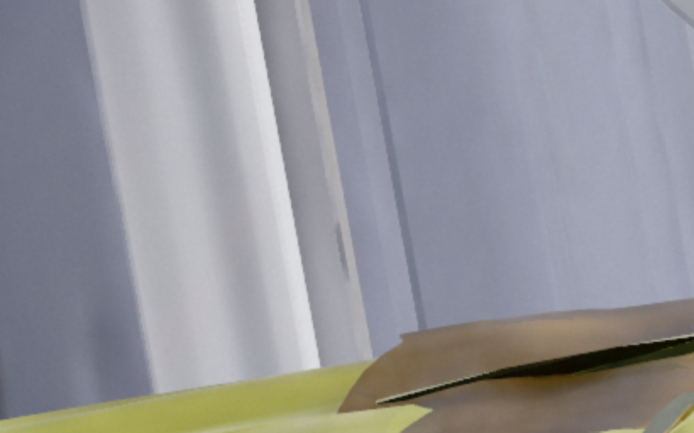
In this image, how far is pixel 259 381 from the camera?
0.41 metres

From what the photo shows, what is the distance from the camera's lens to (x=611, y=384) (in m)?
0.36

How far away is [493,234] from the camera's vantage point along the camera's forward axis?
0.99m

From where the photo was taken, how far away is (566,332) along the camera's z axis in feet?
1.31

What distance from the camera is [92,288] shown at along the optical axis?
2.594ft

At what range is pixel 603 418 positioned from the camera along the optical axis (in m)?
0.35

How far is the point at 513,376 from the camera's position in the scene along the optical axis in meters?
0.38

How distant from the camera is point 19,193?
0.79 meters
